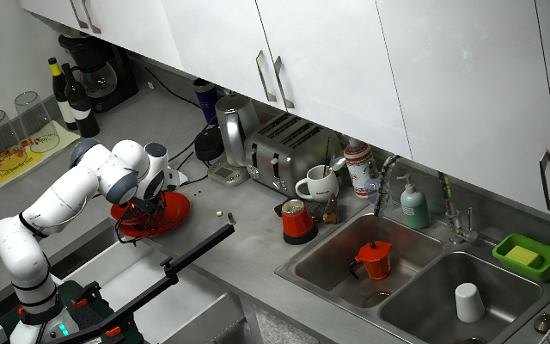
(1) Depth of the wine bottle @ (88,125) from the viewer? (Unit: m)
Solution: Maybe 5.30 m.
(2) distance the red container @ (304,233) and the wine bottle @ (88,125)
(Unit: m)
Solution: Estimated: 1.25 m.
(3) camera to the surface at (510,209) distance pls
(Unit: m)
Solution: Approximately 4.16 m.
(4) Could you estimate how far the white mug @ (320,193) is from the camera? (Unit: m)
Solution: It's 4.53 m away.
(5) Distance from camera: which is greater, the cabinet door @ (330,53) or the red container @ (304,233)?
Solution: The red container lies farther out.
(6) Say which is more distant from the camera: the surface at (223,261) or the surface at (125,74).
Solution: The surface at (125,74).
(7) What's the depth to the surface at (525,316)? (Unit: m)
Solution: About 3.90 m.
